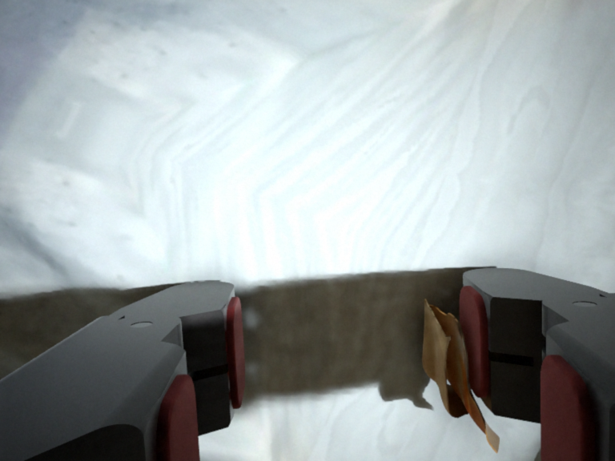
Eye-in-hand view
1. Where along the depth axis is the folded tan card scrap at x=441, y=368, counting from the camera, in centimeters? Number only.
19.5
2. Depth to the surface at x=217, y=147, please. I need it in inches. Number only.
8.6
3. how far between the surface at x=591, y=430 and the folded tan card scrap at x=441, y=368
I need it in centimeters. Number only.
9.2
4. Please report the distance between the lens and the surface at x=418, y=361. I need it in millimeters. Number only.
226
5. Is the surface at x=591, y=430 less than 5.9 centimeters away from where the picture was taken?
No
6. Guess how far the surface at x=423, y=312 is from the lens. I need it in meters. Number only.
0.223
